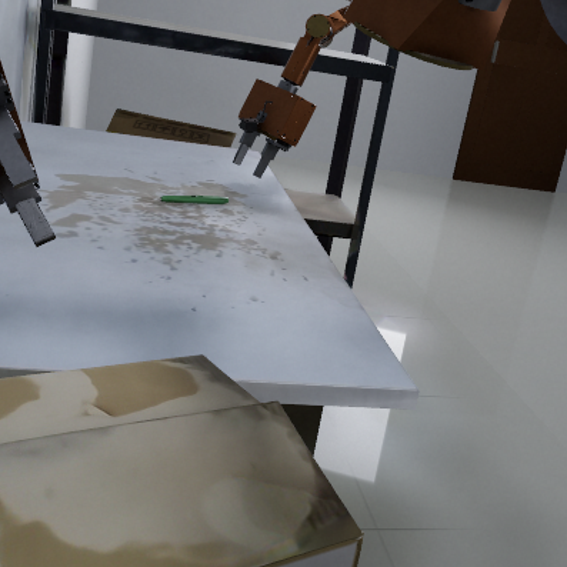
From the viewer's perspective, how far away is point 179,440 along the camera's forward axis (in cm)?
49.3

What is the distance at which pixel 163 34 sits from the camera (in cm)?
182.1

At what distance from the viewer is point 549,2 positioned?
51.4cm

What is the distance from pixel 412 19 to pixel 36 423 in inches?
13.83

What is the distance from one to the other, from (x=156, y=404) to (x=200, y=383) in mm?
52

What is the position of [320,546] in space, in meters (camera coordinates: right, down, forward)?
(0.022, 0.152, 0.458)

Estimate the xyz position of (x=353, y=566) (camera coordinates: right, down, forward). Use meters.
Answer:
(0.044, 0.172, 0.481)

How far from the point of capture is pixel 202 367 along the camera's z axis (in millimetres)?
625

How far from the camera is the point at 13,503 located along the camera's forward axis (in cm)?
42.4

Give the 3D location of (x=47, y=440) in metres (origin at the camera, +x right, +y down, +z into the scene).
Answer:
(-0.139, 0.091, 0.462)

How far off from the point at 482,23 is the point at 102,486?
329mm

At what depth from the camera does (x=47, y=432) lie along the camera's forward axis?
1.637ft

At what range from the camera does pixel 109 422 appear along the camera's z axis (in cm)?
52.0

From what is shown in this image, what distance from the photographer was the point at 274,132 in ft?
4.29

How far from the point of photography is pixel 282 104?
1312 millimetres
